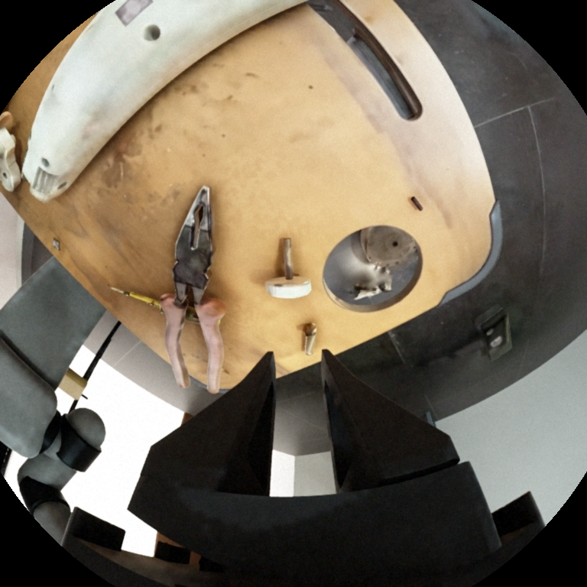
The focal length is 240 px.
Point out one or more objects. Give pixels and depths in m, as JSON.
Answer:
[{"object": "pink handled pliers", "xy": [188, 269], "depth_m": 0.155}, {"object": "yellow-brown chair", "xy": [78, 386], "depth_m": 0.592}, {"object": "white plastic housing", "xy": [74, 141], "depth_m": 0.073}, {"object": "dark rectangular block", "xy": [494, 325], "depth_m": 0.864}, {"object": "white disc", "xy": [293, 287], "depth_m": 0.151}]

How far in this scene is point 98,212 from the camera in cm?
14.3

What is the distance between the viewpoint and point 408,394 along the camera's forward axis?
4.428 ft

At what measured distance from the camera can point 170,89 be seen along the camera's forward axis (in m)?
0.093

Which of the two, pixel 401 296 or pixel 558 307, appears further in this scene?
pixel 558 307

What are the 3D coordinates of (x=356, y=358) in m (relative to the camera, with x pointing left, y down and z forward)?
(-0.305, 0.316, 1.087)

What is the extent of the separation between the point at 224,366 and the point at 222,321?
0.260ft

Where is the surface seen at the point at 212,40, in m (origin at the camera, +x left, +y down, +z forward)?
(0.041, -0.127, 0.064)

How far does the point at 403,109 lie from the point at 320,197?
0.294ft

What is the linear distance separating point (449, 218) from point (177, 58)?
0.650ft

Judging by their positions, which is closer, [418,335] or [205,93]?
[205,93]

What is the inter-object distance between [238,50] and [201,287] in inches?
6.35

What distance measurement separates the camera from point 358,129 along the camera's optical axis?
112 millimetres

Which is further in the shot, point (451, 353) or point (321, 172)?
point (451, 353)

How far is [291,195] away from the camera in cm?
14.1

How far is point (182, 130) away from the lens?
4.41 inches

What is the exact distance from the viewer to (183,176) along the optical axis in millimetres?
132

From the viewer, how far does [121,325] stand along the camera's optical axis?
1.024 meters
